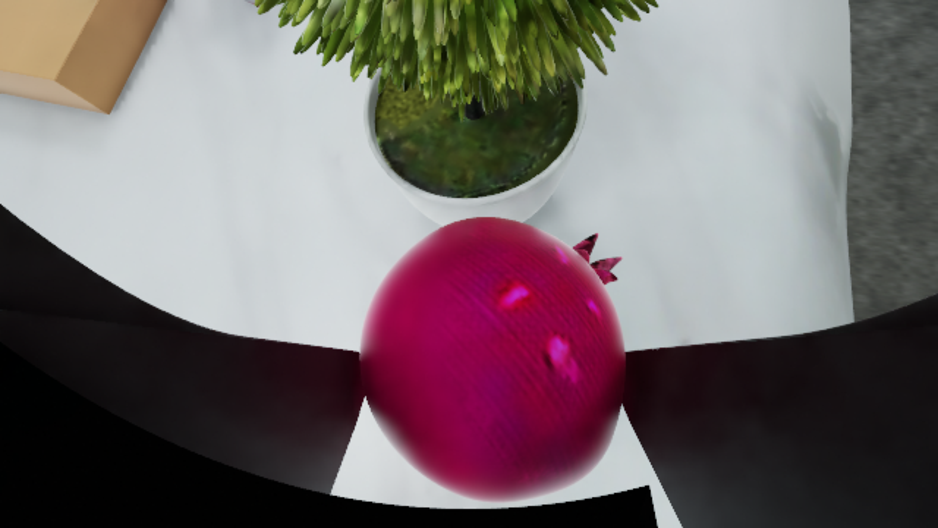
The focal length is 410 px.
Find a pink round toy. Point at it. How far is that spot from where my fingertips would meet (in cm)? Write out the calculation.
Where the fingertips would meet: pixel (487, 367), depth: about 11.6 cm
Pink round toy: pixel (462, 343), depth: about 8.6 cm
Ahead = object depth - fingertip depth = 8.6 - 11.6 = -3.0 cm
Right of the fingertips: about -0.7 cm
Down from the fingertips: about -1.2 cm
Straight-line distance = sqrt(ahead^2 + right^2 + down^2) = sqrt((-3.0)^2 + (-0.7)^2 + (-1.2)^2) = 3.3 cm
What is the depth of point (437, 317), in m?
0.089
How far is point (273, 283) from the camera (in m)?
0.255
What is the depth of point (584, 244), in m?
0.141
